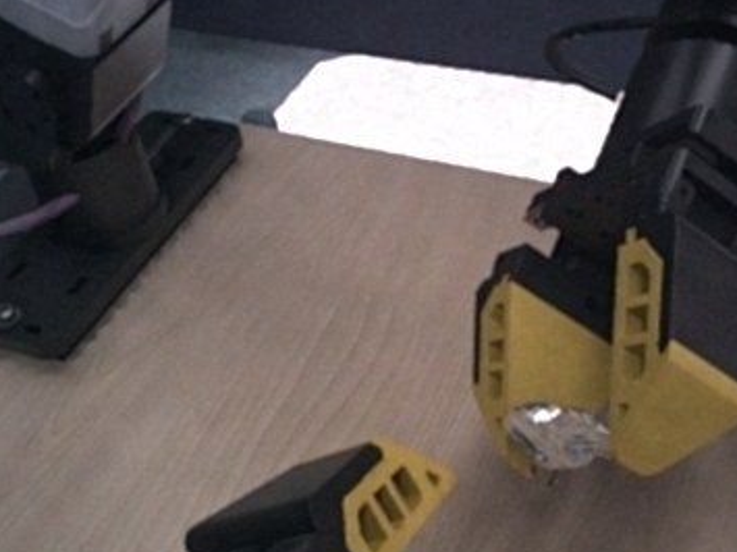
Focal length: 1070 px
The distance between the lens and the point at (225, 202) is 65.3 centimeters.
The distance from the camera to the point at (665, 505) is 45.5 centimeters.
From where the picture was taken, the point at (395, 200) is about 63.4 centimeters away.
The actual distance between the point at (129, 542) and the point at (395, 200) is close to 25.6 centimeters.
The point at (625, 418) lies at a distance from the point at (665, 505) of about 18.8 centimeters.
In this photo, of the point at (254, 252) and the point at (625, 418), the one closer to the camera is the point at (625, 418).
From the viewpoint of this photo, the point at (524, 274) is 36.0 centimeters away.
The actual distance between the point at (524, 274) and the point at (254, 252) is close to 28.2 centimeters.
